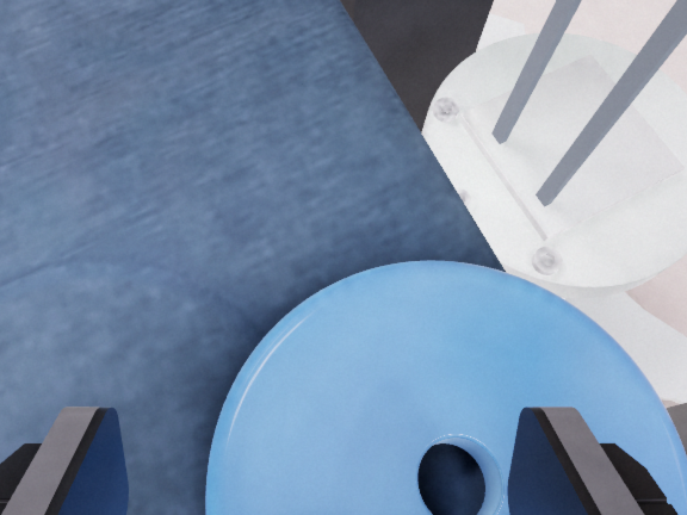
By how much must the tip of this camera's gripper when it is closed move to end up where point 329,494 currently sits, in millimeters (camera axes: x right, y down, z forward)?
(1, 19, 36)

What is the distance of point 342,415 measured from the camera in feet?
0.46

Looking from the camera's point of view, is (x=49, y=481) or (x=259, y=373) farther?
(x=259, y=373)

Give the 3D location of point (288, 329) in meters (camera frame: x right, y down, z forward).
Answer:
(-0.013, 0.017, 0.147)

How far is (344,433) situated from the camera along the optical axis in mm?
138

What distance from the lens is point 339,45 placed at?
19.3 cm

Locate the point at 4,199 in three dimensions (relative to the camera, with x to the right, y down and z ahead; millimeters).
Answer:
(-95, -16, 170)

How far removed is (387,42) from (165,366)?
1.392 feet

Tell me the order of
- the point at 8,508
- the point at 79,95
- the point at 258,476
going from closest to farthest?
the point at 8,508 → the point at 258,476 → the point at 79,95

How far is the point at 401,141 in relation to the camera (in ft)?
0.60

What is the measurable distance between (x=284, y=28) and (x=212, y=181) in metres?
0.06

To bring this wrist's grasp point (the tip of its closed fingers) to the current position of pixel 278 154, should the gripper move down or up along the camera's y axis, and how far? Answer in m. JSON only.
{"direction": "up", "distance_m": 0.061}

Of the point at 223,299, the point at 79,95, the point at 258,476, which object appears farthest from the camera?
the point at 79,95

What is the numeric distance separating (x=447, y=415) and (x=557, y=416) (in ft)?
0.17

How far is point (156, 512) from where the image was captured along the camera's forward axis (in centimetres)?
14.3

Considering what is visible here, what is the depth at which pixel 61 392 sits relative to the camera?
5.98 inches

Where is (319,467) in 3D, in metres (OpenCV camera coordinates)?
(-0.005, 0.045, 0.135)

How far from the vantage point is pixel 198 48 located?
191 mm

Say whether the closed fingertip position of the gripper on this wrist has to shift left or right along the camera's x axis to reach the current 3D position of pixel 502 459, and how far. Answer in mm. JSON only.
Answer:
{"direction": "right", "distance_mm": 38}

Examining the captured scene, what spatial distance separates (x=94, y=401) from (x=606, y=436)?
4.68 inches

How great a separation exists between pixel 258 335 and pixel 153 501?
0.05 m

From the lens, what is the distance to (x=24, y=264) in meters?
0.16

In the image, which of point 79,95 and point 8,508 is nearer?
point 8,508

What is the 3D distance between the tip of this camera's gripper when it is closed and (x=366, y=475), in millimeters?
41

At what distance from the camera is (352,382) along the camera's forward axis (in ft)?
0.47

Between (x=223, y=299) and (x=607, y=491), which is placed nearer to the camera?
(x=607, y=491)

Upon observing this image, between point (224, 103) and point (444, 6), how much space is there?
0.39 metres
